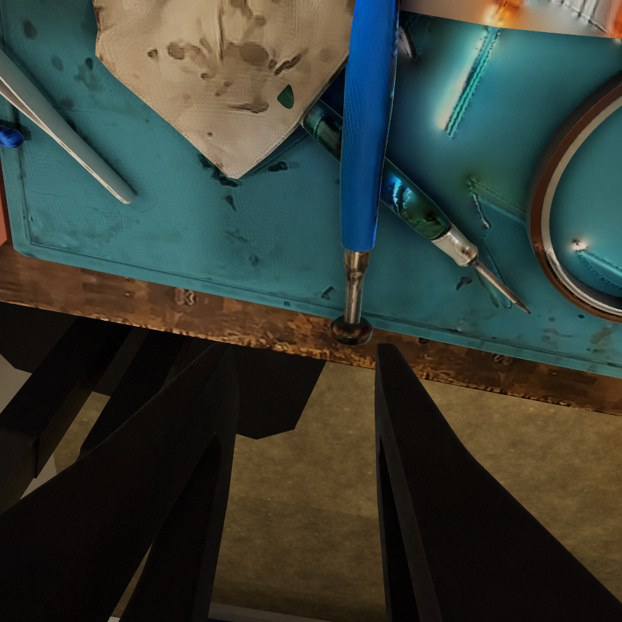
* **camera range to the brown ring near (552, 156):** 0.143 metres
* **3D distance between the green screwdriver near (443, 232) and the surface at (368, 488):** 1.536 metres
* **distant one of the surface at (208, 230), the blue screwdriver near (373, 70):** the surface at (208, 230)
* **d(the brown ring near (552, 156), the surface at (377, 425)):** 0.099 metres
